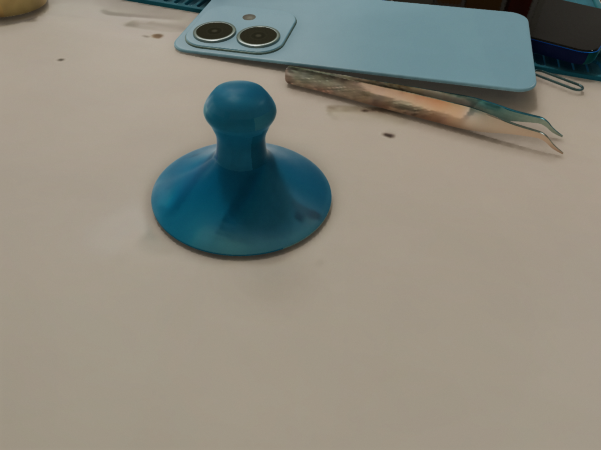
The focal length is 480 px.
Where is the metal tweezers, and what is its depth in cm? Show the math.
Location: (431, 102)
Endpoints: (422, 118), (429, 89)
Size in the image = √((429 − 422)² + (118 − 89)²) = 30 px
Physical size ≈ 1.2 cm
Depth = focal length × physical size ÷ size in the image = 480 × 1.2 ÷ 30 = 19.2 cm
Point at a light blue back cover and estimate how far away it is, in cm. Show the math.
Location: (425, 39)
Endpoints: (198, 14), (532, 54)
Size in the image = √((532 − 198)² + (54 − 14)²) = 336 px
Physical size ≈ 16.2 cm
Depth = focal length × physical size ÷ size in the image = 480 × 16.2 ÷ 336 = 23.1 cm
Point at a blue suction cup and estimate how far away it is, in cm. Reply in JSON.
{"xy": [265, 195], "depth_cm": 13.9}
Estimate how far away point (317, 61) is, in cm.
21.6
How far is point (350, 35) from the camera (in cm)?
23.3
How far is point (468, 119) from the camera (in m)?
0.186
